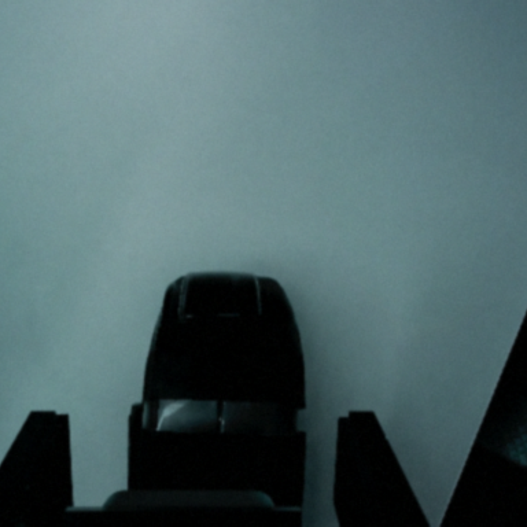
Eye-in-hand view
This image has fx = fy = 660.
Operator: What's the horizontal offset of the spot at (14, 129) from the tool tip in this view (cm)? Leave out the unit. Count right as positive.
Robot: -7.5
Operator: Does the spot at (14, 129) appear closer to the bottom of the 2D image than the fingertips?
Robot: no
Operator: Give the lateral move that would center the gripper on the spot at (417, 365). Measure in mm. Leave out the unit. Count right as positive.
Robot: 79
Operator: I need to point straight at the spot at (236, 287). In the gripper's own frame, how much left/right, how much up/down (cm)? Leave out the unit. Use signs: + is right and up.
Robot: (1.0, 4.0)
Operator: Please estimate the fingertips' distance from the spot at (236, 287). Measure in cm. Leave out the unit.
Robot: 4.8
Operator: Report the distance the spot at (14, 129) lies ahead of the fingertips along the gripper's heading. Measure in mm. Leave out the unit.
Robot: 109
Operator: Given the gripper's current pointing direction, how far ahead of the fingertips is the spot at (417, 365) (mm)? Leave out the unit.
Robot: 71
